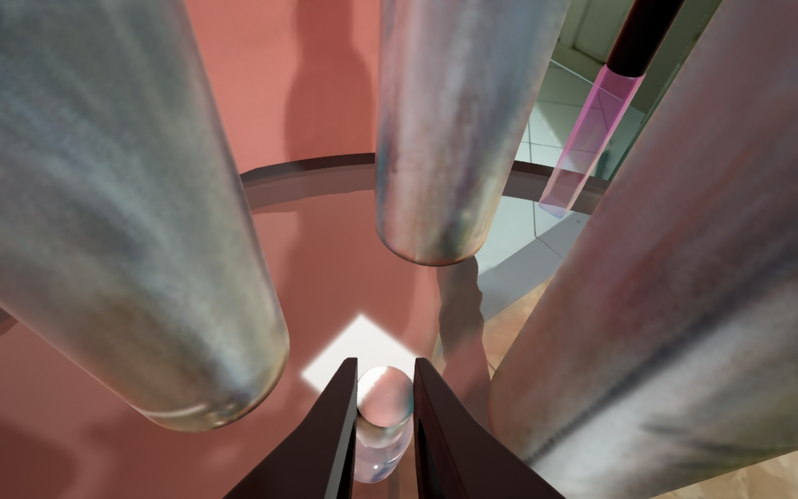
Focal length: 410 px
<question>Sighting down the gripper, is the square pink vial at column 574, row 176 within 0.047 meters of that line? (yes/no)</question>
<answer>No</answer>
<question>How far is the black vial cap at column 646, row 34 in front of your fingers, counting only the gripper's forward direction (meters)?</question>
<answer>Looks like 0.104 meters.</answer>
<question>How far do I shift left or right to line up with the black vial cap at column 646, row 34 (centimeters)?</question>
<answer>Best guess: 10.9 centimeters right.</answer>
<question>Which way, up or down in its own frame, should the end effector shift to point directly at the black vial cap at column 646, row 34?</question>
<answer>For pointing at the black vial cap at column 646, row 34, the required vertical shift in the gripper's frame is up.</answer>
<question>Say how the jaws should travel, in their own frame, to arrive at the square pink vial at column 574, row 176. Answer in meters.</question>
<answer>It's 0.106 meters right, 0.012 meters up and 0.135 meters forward in the gripper's frame.</answer>
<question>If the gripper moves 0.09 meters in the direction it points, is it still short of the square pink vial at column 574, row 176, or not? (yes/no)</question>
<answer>Yes</answer>
